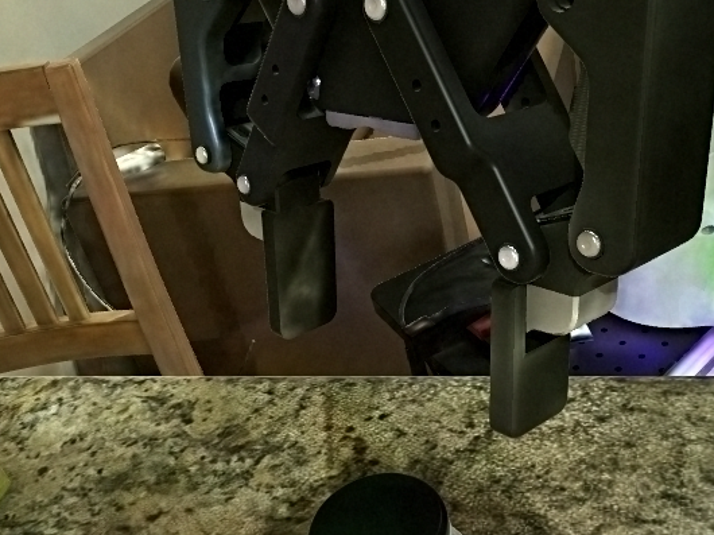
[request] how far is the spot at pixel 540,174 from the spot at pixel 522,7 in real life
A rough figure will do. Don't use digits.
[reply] three centimetres
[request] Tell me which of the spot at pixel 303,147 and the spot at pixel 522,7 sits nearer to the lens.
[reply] the spot at pixel 522,7
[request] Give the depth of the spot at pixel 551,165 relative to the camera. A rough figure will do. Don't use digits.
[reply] eighteen centimetres
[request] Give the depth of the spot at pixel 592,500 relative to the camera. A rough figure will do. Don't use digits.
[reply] thirty-six centimetres
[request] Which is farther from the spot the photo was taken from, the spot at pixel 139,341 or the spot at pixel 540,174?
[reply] the spot at pixel 139,341
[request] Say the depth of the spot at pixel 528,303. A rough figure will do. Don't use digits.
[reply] eighteen centimetres
